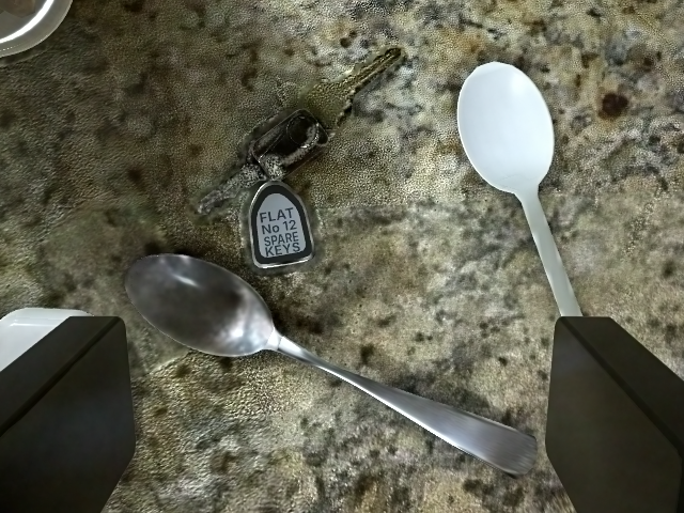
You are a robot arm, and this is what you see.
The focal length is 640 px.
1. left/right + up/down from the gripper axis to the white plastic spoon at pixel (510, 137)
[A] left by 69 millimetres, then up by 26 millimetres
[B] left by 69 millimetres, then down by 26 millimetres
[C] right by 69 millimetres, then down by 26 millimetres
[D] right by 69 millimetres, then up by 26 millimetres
[D] right by 69 millimetres, then up by 26 millimetres
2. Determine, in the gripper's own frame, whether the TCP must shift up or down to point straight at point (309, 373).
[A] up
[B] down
[B] down
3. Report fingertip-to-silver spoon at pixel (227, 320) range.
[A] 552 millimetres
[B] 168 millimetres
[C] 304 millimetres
[B] 168 millimetres
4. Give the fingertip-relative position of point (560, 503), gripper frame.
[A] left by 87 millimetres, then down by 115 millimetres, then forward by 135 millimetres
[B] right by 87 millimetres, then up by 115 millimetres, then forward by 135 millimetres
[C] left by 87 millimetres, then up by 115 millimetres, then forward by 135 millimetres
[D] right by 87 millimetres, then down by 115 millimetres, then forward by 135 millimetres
[D] right by 87 millimetres, then down by 115 millimetres, then forward by 135 millimetres
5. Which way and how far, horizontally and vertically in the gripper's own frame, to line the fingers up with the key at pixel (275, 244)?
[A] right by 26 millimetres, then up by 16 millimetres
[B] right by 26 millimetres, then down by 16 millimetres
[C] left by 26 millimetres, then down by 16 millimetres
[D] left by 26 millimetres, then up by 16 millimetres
[C] left by 26 millimetres, then down by 16 millimetres
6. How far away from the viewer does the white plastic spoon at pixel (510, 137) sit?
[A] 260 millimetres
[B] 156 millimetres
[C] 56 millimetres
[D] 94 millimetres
[A] 260 millimetres
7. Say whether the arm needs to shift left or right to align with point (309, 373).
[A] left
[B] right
[A] left
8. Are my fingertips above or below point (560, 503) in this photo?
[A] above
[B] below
[A] above
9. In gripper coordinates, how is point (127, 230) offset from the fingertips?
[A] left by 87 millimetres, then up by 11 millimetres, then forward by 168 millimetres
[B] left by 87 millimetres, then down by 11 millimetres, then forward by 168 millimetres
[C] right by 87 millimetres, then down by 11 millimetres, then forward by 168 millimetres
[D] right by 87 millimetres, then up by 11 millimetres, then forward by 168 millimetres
[B] left by 87 millimetres, then down by 11 millimetres, then forward by 168 millimetres
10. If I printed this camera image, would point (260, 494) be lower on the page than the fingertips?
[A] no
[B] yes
[B] yes
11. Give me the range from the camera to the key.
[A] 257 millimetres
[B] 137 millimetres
[A] 257 millimetres
